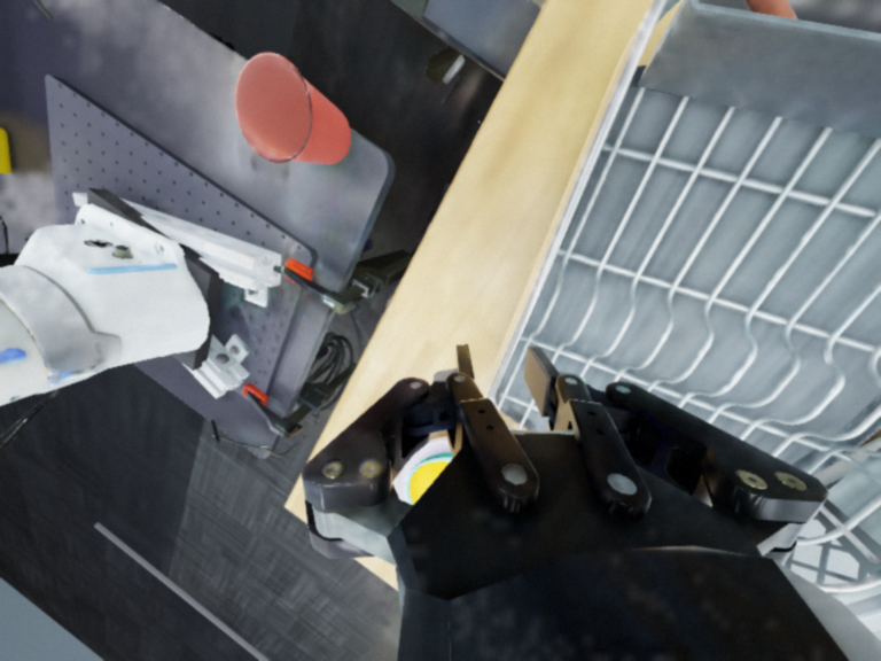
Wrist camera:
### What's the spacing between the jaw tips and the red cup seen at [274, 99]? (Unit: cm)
roughly 33.3 centimeters

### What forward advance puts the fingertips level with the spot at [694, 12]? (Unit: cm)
roughly 1.2 centimeters

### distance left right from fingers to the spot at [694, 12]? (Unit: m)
0.077 meters right

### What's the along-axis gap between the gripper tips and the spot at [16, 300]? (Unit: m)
roughly 0.088 meters

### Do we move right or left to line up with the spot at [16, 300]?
left

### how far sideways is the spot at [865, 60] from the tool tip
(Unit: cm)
14.9 centimeters right

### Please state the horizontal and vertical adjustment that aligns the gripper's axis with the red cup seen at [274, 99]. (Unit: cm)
19.7 centimeters left / 18.8 centimeters up

